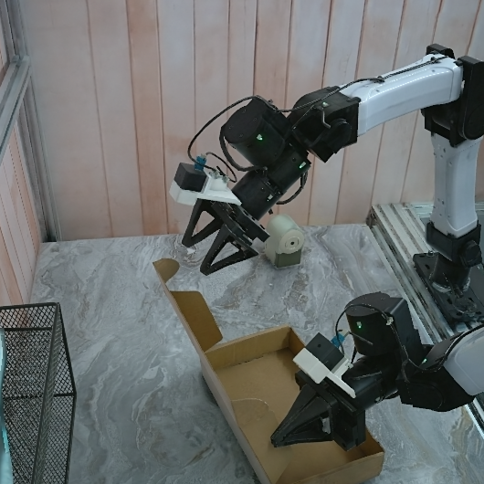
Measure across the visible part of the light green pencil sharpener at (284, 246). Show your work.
Actual span ≈ 10.4 cm
Edges: (284, 213), (284, 266)
Apparent span = 266 − 213 = 53 px
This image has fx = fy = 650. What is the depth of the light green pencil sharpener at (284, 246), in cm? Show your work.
Depth = focal length × actual span ÷ apparent span = 650 × 10.4 ÷ 53 = 127.5 cm
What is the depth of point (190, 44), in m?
1.242
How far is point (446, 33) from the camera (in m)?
1.268
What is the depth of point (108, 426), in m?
0.987
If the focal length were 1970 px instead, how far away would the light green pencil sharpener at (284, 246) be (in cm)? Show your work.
Depth = focal length × actual span ÷ apparent span = 1970 × 10.4 ÷ 53 = 386.6 cm
